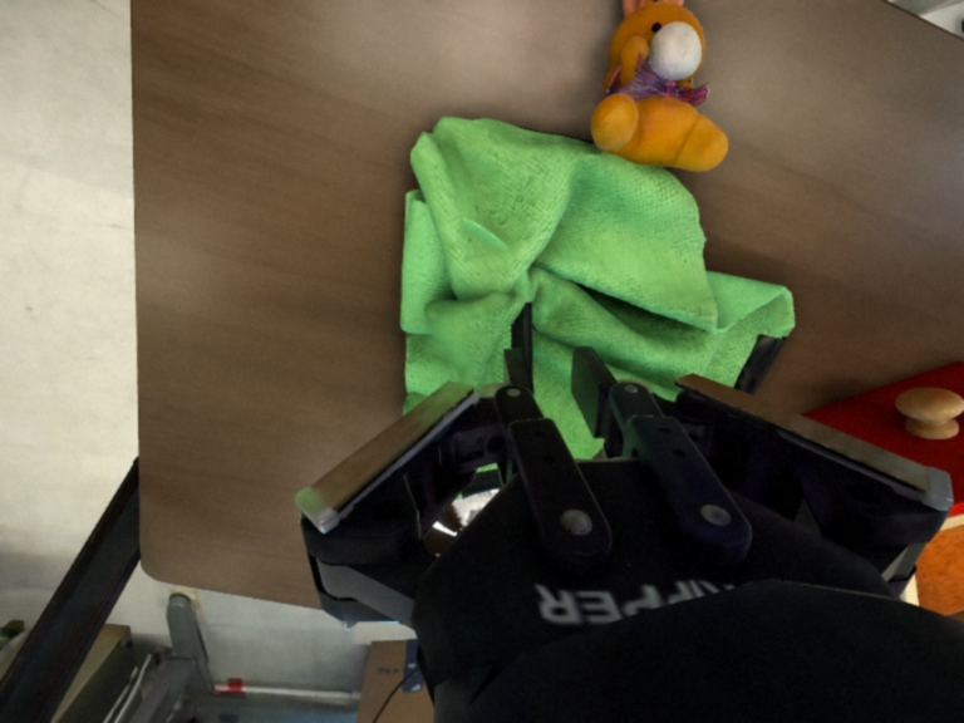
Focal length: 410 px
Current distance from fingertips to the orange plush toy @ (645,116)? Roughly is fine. 4in from the fingertips.
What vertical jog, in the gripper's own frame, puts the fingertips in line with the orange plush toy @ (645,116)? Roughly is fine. You'd move 4in up.
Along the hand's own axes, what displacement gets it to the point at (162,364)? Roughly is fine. Shift 8in left, 1in down and 2in forward.
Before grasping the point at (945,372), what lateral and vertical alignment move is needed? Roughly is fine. Roughly 10in right and 1in down.
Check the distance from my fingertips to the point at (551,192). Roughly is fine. 3in.
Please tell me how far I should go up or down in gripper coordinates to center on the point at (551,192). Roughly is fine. Move 3in up.
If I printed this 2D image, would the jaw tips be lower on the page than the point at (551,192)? Yes.
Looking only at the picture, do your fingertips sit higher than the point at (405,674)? Yes.
